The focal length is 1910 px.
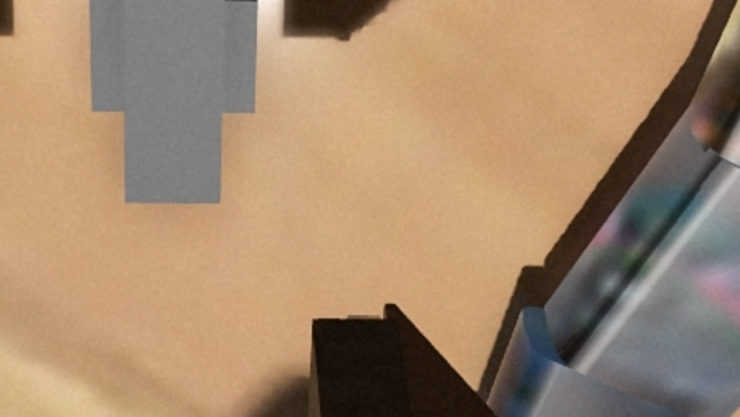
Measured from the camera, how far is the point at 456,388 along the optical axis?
0.426 feet

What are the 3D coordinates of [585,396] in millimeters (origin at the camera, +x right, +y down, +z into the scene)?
(21, 18, 191)

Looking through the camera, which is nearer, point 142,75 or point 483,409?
point 483,409

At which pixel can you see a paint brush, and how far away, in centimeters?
(714,256), 17.9 centimeters

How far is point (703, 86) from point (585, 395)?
3.4cm

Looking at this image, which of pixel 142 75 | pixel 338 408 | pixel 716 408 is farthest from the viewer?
pixel 716 408

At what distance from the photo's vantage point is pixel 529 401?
7.52 inches

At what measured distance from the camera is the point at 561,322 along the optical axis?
0.19 m

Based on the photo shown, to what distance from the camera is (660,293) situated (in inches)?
7.14

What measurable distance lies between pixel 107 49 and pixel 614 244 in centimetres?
5.2

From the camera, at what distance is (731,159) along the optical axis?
174 millimetres

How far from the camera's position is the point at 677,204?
177mm

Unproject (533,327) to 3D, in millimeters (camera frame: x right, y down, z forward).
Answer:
(16, 12, 191)

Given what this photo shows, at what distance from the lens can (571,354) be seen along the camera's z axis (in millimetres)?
186

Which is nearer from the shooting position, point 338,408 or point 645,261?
point 338,408

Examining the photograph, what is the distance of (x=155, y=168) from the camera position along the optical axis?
17.6cm

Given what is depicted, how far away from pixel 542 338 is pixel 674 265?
17mm
